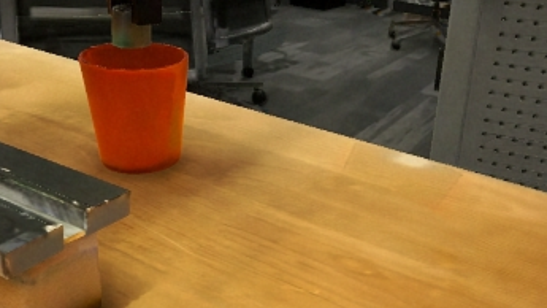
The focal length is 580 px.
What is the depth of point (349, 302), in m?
0.310
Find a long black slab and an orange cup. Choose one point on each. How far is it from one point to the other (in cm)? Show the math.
Long black slab: pixel (27, 248), depth ≈ 23.9 cm
Orange cup: pixel (126, 80), depth ≈ 39.7 cm
Offset in the image plane ≈ 7.7 cm
Depth offset = 39.7 − 23.9 = 15.8 cm
Distance = √(offset in the image plane² + depth offset²) = √(7.7² + 15.8²) = 17.6 cm
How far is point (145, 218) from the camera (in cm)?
37.6
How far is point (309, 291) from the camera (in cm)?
31.7
